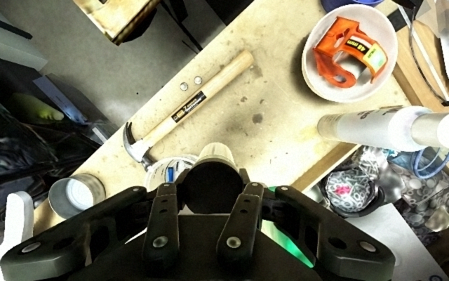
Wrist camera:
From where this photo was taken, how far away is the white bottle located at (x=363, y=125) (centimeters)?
roughly 20.0 cm
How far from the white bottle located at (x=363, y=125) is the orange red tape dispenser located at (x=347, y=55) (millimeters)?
roughly 123 mm
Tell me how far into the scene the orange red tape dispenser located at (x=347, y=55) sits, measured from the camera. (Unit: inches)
roughly 9.5 in
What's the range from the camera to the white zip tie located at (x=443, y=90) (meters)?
roughly 0.271 m
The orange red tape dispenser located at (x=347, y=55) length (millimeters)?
roughly 108 mm
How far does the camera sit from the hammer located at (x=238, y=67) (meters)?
roughly 0.272 m
